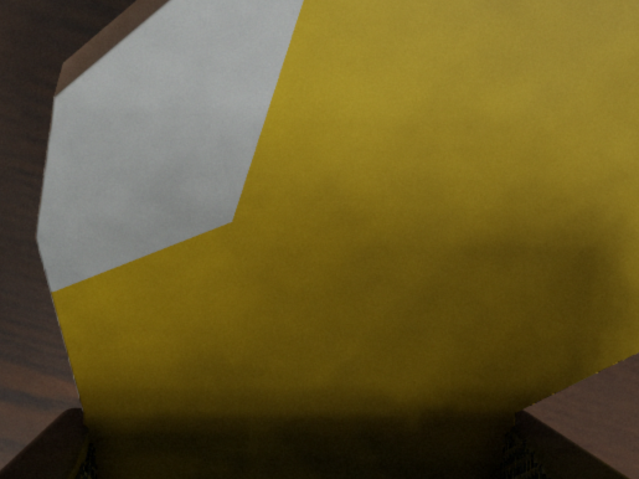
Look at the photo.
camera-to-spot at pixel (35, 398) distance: 13 inches
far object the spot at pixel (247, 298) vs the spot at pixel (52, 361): the spot at pixel (52, 361)
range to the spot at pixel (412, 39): 4 inches
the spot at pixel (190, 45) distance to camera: 4 inches
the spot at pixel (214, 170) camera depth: 4 inches
